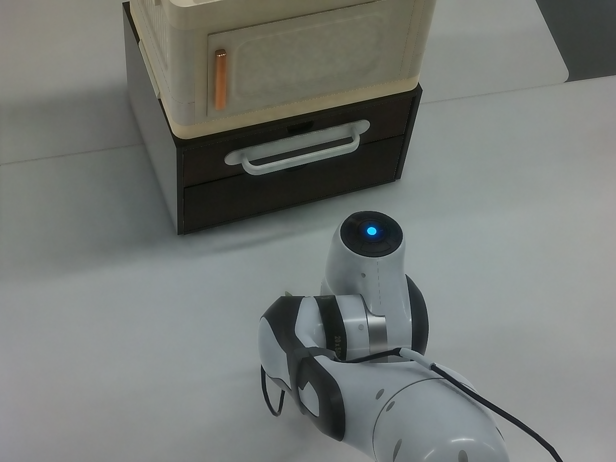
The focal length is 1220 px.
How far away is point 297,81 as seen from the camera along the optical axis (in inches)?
60.69

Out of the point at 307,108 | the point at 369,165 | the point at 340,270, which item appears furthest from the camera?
the point at 369,165

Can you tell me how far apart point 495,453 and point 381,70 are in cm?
70.7

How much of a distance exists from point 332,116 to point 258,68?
16.8cm

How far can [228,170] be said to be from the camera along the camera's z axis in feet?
5.400

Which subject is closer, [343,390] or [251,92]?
[343,390]

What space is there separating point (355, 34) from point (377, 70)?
87 millimetres

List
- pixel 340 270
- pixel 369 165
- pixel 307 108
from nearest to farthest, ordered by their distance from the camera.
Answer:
pixel 340 270, pixel 307 108, pixel 369 165

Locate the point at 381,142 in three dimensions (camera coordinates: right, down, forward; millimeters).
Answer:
(104, -125, 1718)

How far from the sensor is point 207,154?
159.7 cm

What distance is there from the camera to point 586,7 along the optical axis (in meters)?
2.611

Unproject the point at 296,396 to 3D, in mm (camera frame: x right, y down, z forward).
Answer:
(-11, 165, 1210)

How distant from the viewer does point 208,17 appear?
4.551 feet

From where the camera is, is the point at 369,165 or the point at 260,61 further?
the point at 369,165

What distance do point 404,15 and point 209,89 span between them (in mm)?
258

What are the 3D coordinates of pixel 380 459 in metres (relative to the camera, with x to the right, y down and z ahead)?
(0.063, 0.199, 1.055)

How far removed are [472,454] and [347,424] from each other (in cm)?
17.1

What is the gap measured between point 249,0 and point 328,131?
30.4cm

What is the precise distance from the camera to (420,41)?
1.557 metres

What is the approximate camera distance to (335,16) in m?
1.458

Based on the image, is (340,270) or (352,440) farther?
(340,270)

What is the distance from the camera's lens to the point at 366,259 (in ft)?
4.260

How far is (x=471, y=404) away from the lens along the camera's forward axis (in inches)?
40.78
